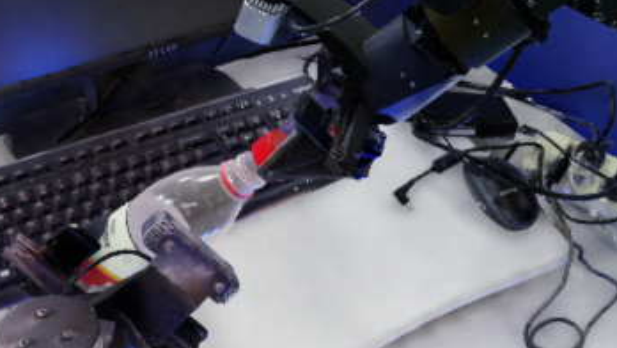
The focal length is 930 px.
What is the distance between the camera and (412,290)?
0.888 meters

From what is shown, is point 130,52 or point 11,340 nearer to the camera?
point 11,340

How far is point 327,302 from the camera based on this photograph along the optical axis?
0.870m

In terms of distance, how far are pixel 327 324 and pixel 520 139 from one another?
1.462 feet

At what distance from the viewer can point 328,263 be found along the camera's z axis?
90.8 centimetres

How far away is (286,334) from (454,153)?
0.282m

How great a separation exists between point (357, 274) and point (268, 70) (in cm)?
35.3

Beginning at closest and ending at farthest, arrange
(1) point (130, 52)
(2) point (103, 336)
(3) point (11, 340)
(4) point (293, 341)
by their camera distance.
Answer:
(3) point (11, 340)
(2) point (103, 336)
(4) point (293, 341)
(1) point (130, 52)

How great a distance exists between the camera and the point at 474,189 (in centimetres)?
97.2

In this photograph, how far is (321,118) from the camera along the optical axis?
1.872ft

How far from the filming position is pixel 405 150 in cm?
104.9

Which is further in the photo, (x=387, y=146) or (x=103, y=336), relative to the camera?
(x=387, y=146)

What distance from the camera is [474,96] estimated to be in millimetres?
1102

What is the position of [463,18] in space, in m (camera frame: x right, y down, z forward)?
(0.088, -0.088, 0.521)

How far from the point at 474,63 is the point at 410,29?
0.139 feet

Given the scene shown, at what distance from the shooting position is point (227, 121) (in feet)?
3.324

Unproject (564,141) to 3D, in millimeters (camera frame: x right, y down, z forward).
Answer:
(313, -40, 1126)
